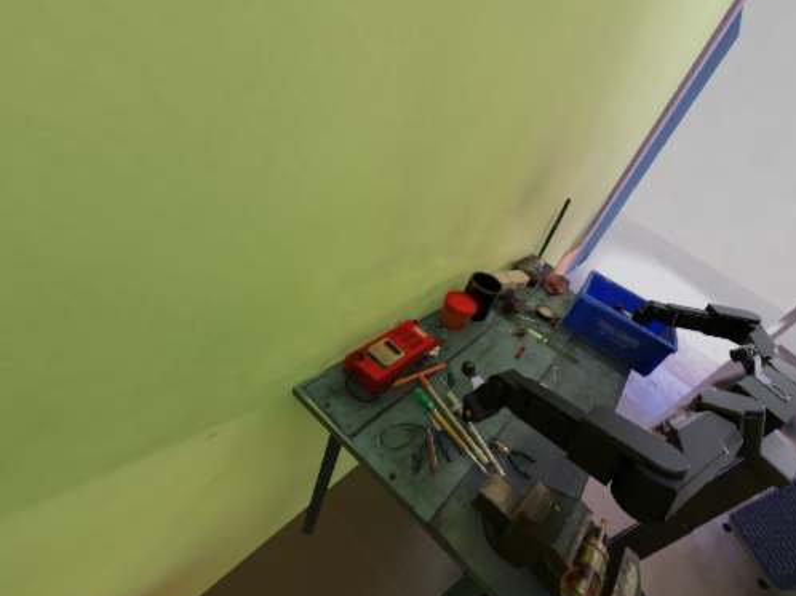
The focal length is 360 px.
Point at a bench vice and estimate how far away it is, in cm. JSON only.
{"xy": [531, 523], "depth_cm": 64.4}
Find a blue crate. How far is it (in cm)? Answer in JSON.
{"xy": [597, 294], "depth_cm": 165.9}
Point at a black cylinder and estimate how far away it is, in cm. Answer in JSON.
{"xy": [477, 288], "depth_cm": 124.0}
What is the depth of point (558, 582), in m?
0.65
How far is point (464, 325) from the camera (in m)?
1.23
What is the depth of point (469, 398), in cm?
84.0
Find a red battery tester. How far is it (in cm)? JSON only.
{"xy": [409, 339], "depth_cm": 103.0}
